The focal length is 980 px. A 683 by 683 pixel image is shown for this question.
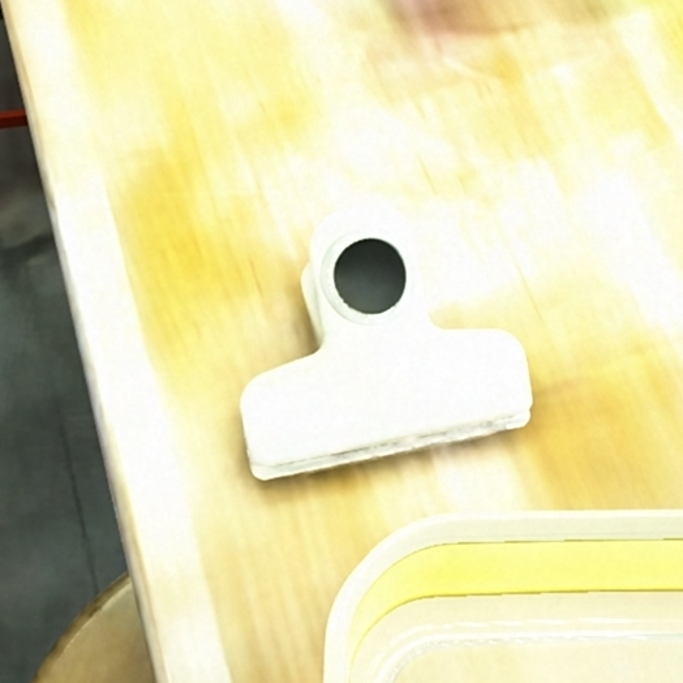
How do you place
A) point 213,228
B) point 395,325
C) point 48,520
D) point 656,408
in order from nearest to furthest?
point 395,325 → point 656,408 → point 213,228 → point 48,520

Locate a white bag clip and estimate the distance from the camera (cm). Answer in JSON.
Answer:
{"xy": [322, 424], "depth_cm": 28.5}

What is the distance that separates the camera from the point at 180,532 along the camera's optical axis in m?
0.289

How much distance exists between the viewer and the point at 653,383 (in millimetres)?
325

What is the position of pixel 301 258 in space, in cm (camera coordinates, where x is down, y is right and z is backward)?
(-2.8, -1.4, -33.9)

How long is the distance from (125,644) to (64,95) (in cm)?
34.2

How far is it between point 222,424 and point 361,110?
13.7 cm

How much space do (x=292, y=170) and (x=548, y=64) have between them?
11.3 centimetres

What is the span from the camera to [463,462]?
12.08 inches

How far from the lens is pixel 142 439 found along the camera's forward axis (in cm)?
30.3

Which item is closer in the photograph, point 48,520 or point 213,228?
point 213,228

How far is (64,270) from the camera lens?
1.090 ft

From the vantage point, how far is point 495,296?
1.107 ft

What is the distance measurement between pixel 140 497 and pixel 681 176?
22.9 centimetres

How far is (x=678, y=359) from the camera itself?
331 mm

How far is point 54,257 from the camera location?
145.7cm

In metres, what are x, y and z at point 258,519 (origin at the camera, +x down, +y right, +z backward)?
(0.054, -0.025, -0.293)

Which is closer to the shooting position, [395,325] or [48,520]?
[395,325]
